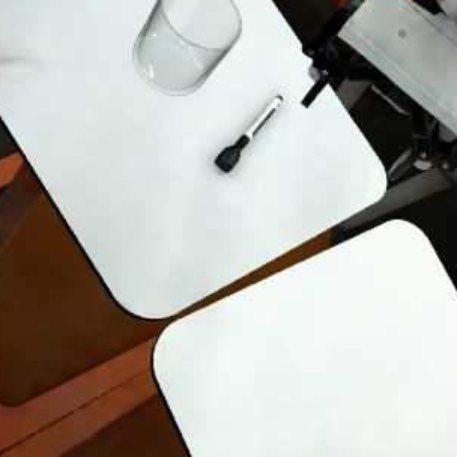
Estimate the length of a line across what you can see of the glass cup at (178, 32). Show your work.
Physical span ≈ 7.8 cm
Edge pixels: (151, 10), (219, 64)
Span in the image = √((219 - 151)² + (64 - 10)²) = 87 px
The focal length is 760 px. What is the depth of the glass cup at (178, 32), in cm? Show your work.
Depth = focal length · physical span / span in the image = 760 · 7.8 / 87 = 68.1 cm
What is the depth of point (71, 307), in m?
1.251
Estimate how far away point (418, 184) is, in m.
1.477
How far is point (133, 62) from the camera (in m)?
0.749
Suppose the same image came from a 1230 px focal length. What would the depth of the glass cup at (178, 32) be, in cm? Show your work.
Depth = focal length · physical span / span in the image = 1230 · 7.8 / 87 = 110.3 cm
